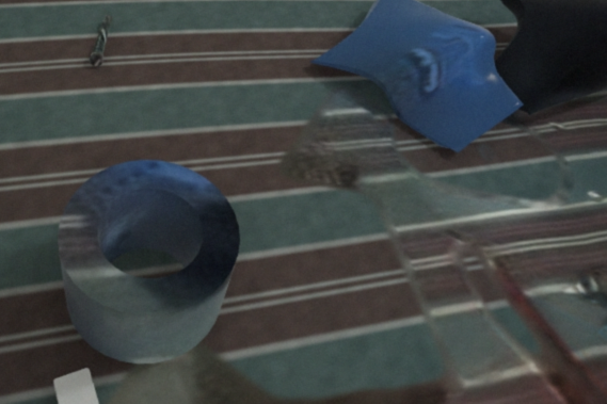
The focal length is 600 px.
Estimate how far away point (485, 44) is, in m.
0.346
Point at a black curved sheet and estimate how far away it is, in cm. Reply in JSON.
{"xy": [534, 64], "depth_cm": 35.5}
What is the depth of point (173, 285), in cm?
21.0
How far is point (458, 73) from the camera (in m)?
0.344
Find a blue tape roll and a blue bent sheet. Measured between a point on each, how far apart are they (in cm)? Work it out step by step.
Blue tape roll: pixel (157, 190), depth ≈ 23.5 cm
Blue bent sheet: pixel (442, 84), depth ≈ 34.4 cm
Difference in the image plane ≈ 15.7 cm
Depth difference = 34.4 - 23.5 = 10.9 cm
Straight-line distance = sqrt(difference in the image plane^2 + depth difference^2) = sqrt(15.7^2 + 10.9^2) = 19.1 cm
